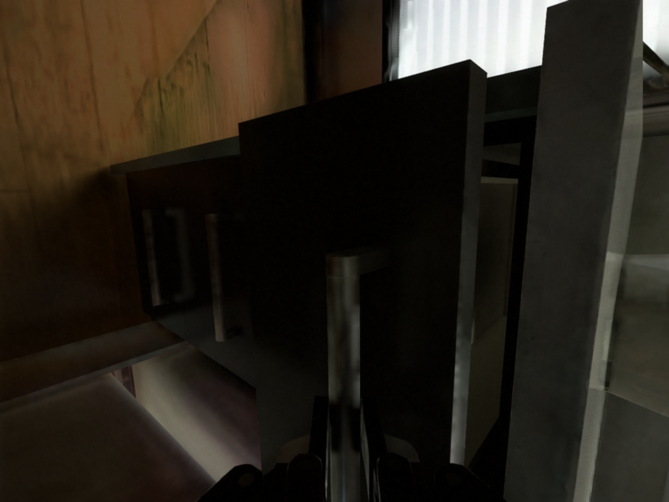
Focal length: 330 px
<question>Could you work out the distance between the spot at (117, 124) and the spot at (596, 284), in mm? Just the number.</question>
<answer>935</answer>
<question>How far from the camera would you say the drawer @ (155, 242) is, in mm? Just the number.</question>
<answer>639</answer>
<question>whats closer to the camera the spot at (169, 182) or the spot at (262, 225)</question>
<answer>spot at (262, 225)</answer>
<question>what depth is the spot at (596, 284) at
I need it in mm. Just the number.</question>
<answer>172</answer>
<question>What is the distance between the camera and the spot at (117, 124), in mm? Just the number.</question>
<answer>772</answer>
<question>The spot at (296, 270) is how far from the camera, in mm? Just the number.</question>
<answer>200</answer>
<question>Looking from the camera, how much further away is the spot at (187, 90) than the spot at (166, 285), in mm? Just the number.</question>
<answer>246</answer>
